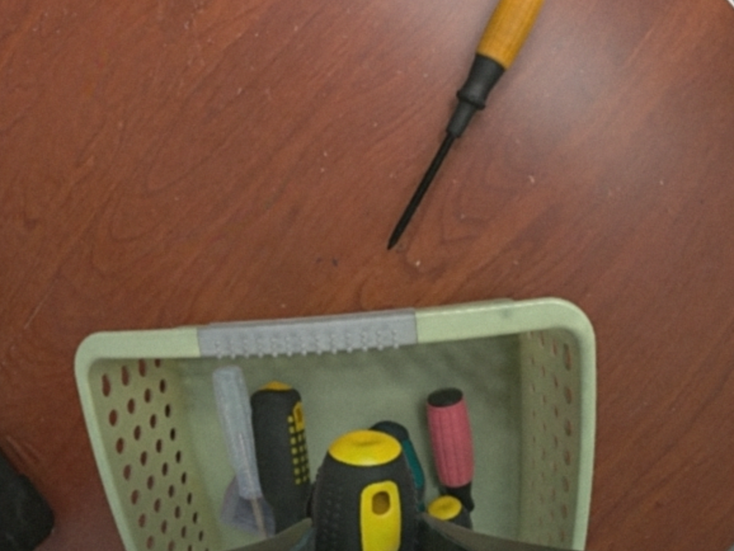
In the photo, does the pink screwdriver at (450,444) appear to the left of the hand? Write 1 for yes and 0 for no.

0

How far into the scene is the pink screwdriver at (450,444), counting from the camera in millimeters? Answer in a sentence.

The pink screwdriver at (450,444) has a depth from the camera of 212 mm.

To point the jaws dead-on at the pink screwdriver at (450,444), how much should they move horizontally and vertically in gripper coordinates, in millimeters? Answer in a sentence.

The alignment correction needed for the pink screwdriver at (450,444) in the gripper frame is 47 mm to the right and 15 mm down.

